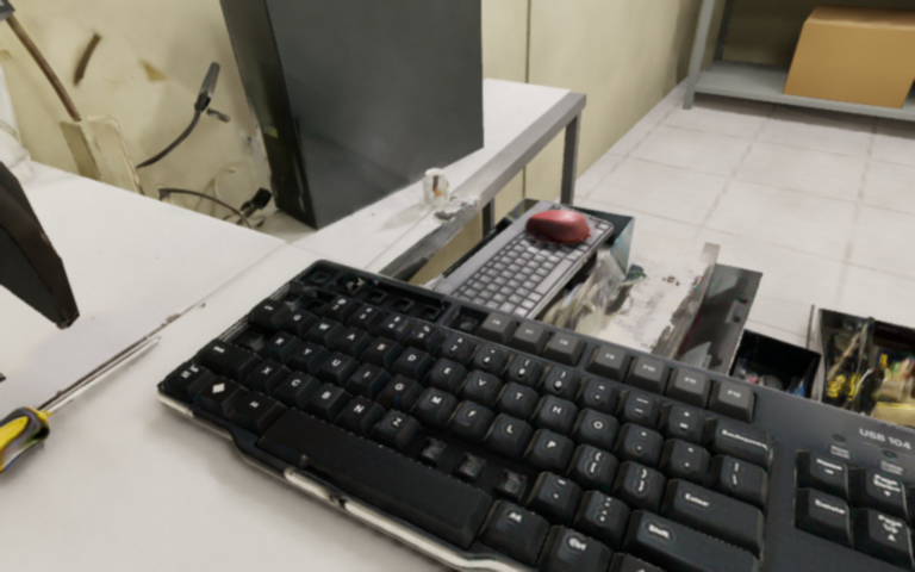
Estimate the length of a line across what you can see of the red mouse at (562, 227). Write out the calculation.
Actual size ≈ 10.0 cm
Edges: (525, 227), (594, 227)
Apparent size = 594 − 525 = 69 px
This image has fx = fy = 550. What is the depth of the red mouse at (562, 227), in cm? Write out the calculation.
Depth = focal length × actual size / apparent size = 550 × 10.0 / 69 = 79.7 cm
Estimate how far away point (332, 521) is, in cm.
23.5
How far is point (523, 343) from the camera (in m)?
0.29
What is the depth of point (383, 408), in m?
0.26
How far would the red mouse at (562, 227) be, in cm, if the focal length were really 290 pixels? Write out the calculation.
Depth = focal length × actual size / apparent size = 290 × 10.0 / 69 = 42.0 cm
